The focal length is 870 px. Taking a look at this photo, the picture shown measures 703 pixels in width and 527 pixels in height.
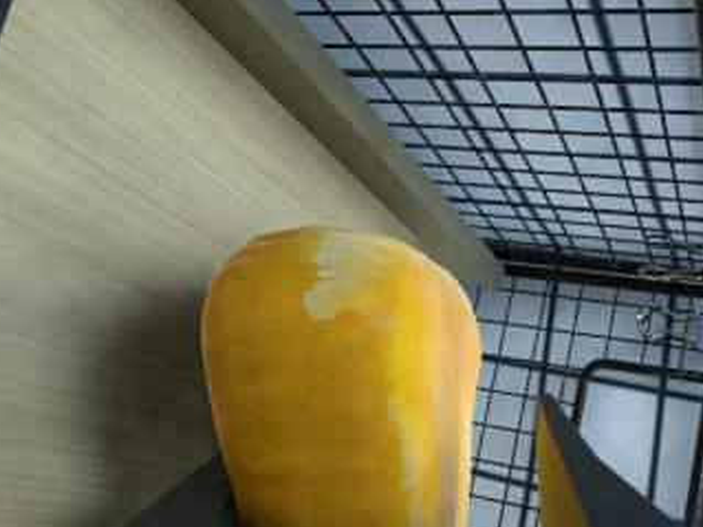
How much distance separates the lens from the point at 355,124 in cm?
21.1

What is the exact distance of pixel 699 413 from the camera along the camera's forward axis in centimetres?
28.9

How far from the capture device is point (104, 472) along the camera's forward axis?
0.550 feet

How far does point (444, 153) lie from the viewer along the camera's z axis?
0.266 m

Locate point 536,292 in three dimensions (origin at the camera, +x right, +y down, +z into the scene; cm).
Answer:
(7.1, 1.1, 32.9)

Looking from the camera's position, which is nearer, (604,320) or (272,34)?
(272,34)

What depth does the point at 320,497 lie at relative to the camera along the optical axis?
0.446 ft

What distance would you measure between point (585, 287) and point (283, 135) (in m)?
0.156

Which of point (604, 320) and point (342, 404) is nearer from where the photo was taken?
point (342, 404)

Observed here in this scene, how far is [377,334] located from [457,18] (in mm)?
94

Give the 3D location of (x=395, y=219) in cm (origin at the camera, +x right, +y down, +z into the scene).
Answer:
(1.4, -1.3, 27.1)

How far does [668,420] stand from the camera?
11.52 inches

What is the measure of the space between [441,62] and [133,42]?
0.079 meters

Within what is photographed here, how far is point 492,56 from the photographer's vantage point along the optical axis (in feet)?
0.669

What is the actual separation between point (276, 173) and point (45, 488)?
0.090 meters

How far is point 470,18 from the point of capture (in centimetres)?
19.0

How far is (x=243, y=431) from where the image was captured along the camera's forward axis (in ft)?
0.436

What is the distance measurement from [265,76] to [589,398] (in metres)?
0.177

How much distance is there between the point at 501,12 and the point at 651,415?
17.7 cm

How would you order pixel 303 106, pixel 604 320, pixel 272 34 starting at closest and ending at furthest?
pixel 272 34 → pixel 303 106 → pixel 604 320

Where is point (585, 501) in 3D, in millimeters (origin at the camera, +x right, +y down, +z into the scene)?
(39, 40, 140)

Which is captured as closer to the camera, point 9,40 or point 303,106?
point 9,40

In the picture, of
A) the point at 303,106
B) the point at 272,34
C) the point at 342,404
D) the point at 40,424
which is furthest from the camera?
the point at 303,106
